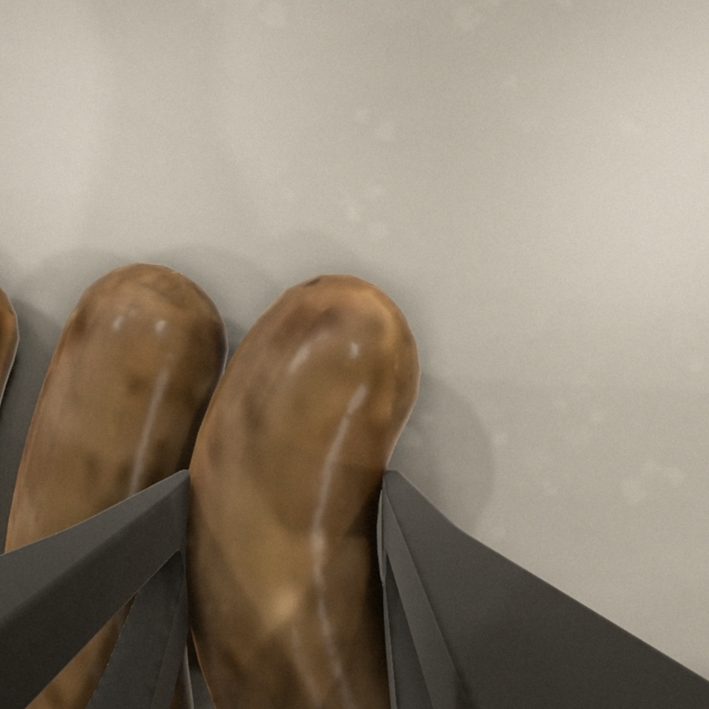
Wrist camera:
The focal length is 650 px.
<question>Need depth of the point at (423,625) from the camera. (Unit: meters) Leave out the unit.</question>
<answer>0.062</answer>
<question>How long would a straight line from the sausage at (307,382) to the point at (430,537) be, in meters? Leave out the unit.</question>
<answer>0.033</answer>
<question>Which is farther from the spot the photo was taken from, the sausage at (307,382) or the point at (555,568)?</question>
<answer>point at (555,568)</answer>
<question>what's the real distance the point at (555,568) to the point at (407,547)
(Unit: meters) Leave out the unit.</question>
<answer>0.080</answer>
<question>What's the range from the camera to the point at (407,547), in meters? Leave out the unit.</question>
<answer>0.073</answer>
